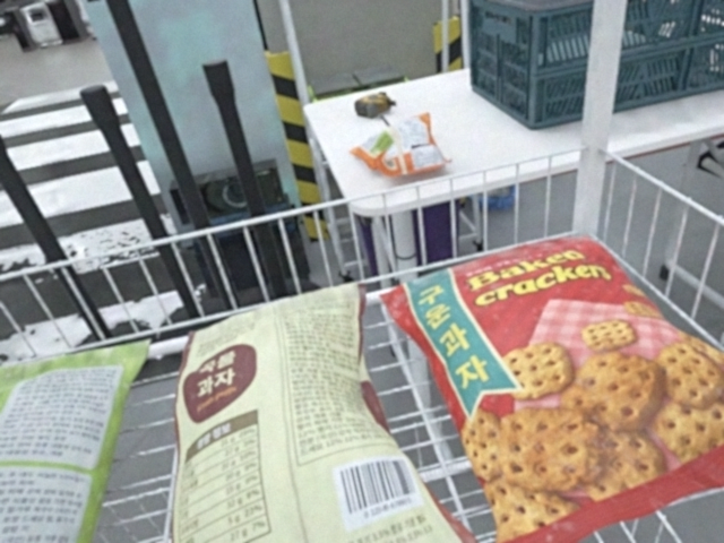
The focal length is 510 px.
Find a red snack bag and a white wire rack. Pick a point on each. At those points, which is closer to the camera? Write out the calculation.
Red snack bag: at (546, 347), depth ~ 28.7 cm
White wire rack: at (600, 60), depth ~ 35.1 cm
Depths: 28.7 < 35.1
Closer: red snack bag
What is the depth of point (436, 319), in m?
0.335
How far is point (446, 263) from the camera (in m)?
0.422
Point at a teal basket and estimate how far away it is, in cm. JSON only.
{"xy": [523, 85], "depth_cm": 92.1}
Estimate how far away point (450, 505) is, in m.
1.166
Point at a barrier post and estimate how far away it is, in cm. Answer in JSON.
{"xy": [220, 94], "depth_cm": 140.4}
